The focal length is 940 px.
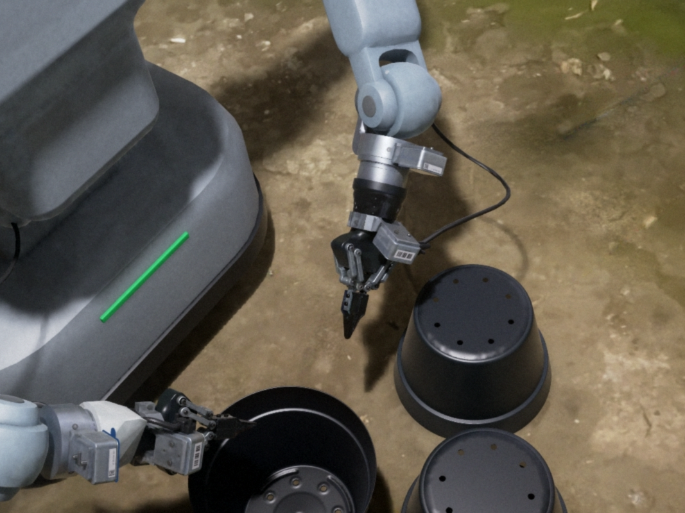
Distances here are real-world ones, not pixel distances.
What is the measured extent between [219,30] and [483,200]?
2.090 feet

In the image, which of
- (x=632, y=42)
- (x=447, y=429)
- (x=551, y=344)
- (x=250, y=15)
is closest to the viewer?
(x=447, y=429)

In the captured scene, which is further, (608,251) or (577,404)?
(608,251)

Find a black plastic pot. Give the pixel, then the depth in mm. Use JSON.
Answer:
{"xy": [499, 379], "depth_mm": 1196}

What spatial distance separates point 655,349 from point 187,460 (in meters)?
0.704

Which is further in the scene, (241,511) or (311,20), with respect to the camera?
(311,20)

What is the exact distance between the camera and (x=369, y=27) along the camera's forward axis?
44.16 inches

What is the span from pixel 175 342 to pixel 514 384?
1.533 feet

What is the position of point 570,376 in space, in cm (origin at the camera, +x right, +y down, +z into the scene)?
(32.0, 16.9, 131.8)

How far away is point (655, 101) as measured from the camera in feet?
5.277

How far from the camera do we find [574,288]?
1403mm

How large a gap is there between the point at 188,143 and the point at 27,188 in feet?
1.176

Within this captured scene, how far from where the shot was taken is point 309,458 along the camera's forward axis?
1264 millimetres

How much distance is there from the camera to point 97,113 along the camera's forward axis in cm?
95.3

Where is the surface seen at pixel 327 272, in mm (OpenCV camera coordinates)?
(-23, 25, 1467)

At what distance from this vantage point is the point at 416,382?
49.65 inches

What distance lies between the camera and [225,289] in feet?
4.464

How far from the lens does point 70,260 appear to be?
1.161m
